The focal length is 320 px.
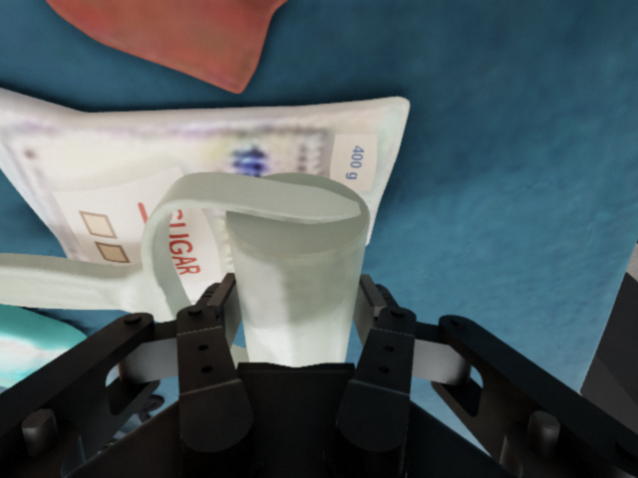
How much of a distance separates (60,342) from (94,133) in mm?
187

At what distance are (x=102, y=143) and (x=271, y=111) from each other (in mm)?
79

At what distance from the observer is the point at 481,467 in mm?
57

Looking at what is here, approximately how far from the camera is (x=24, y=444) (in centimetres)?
6.1

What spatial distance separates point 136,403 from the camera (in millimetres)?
93

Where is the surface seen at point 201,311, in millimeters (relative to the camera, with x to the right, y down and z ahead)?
(-39, 24, 105)

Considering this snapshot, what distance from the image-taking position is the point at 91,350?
83mm

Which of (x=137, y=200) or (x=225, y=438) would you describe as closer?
(x=225, y=438)

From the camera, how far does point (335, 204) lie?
113 millimetres

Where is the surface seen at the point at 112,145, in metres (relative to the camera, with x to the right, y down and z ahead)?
(-0.095, -0.043, 0.142)

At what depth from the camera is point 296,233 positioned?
0.332ft

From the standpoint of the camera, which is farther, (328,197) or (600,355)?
(600,355)

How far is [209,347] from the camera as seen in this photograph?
78 mm

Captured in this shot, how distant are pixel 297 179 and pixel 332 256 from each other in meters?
0.045

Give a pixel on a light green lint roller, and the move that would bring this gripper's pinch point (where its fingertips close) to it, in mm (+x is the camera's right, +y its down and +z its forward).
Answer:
[280,228], offset (-2, -30, -48)

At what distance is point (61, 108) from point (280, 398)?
0.537 ft

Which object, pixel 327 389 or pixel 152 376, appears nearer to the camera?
pixel 327 389

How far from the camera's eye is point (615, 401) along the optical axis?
1.684 ft
